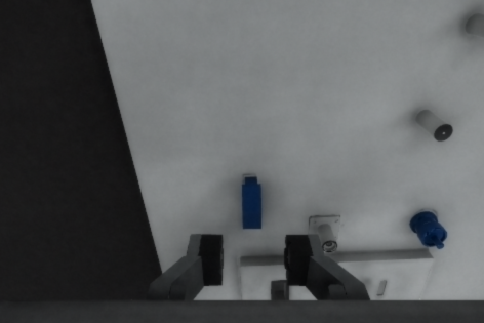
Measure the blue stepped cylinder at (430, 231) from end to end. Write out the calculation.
True size: about 2.3 cm
Edges: (417, 214), (442, 247)
Size in pixels = sqrt((442 - 417)^2 + (247 - 214)^2) = 41 px
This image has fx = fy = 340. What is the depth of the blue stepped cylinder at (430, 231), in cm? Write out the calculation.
Depth = focal length * true size / size in pixels = 340 * 2.3 / 41 = 19.1 cm
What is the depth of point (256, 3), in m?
0.14
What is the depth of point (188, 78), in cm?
15.1
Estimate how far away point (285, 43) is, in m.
0.14
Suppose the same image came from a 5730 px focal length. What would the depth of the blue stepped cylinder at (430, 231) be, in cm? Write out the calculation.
Depth = focal length * true size / size in pixels = 5730 * 2.3 / 41 = 321.4 cm
